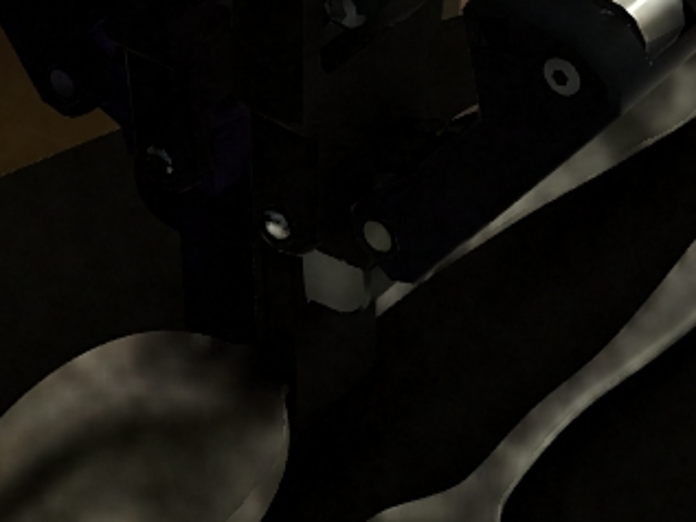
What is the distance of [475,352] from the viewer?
39.8cm

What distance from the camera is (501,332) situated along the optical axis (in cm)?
40.2

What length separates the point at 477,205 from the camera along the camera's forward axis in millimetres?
316

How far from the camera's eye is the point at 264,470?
35.7cm

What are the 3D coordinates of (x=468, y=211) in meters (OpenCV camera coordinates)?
(0.016, -0.006, 0.318)

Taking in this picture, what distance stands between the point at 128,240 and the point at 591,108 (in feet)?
0.471

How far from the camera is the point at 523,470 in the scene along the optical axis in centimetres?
36.7

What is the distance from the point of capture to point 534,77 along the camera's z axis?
0.297 m

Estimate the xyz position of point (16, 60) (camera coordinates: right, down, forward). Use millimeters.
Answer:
(-236, -143, 1724)

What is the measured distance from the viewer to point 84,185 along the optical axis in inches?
16.99

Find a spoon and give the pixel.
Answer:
(185, 444)

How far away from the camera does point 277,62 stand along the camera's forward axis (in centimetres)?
32.0

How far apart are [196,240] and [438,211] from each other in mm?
55

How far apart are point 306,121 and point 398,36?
0.068 feet
